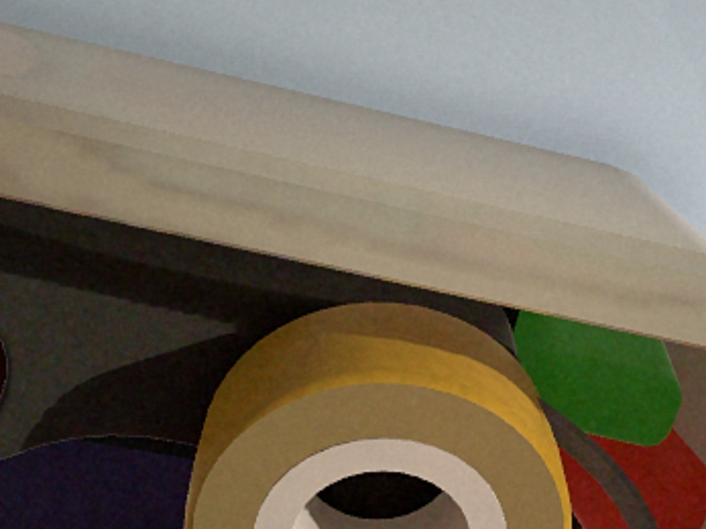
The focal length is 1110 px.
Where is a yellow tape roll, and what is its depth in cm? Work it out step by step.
Position in the image: (511, 511)
Opposite edges: (189, 491), (567, 491)
Size in pixels = 567 - 189 = 378 px
Actual size ~ 4.1 cm
Distance = focal length * actual size / size in pixels = 1110 * 4.1 / 378 = 12.0 cm
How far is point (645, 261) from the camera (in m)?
0.096
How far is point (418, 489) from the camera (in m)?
0.141
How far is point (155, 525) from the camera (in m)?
0.178
